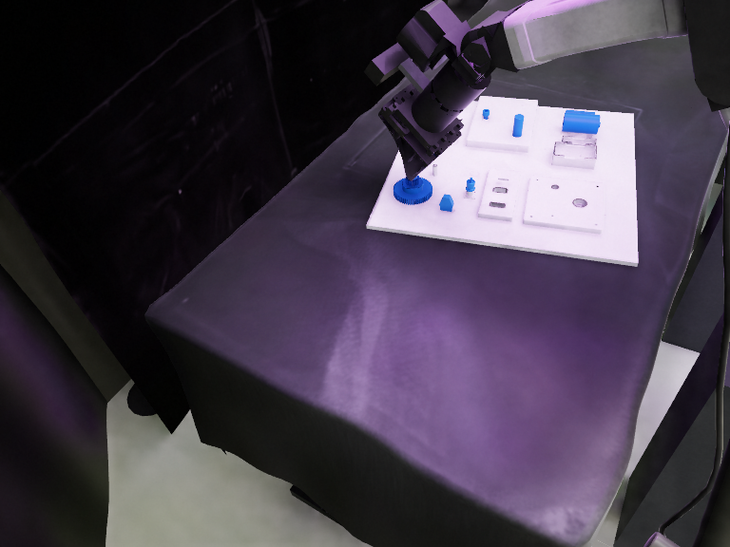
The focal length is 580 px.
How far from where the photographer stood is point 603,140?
0.986 m

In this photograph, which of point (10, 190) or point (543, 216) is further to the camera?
point (10, 190)

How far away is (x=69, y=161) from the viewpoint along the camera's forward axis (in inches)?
39.96

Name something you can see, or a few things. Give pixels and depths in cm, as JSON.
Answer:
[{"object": "large blue cylinder", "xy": [590, 126], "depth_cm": 98.0}, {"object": "large blue round gear", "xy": [419, 195], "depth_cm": 90.5}]

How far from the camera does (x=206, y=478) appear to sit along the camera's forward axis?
141.6cm

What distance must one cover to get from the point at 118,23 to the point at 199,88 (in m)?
0.247

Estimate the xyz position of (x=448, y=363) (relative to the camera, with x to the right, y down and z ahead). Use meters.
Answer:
(0.101, 0.109, 0.704)

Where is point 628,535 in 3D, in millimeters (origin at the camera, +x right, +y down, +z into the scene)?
(445, 442, 980)

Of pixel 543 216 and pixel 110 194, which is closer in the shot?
pixel 543 216

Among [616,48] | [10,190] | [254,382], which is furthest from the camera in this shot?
[616,48]

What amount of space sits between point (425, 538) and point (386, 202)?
48.4 cm

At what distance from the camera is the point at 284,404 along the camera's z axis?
718mm

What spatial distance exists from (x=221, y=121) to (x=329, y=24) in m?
0.492

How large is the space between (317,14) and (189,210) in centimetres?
67.7

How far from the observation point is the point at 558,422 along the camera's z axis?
2.099 feet

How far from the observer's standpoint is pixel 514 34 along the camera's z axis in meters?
0.612

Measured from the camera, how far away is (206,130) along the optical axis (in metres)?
1.355

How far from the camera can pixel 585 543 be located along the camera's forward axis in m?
0.563
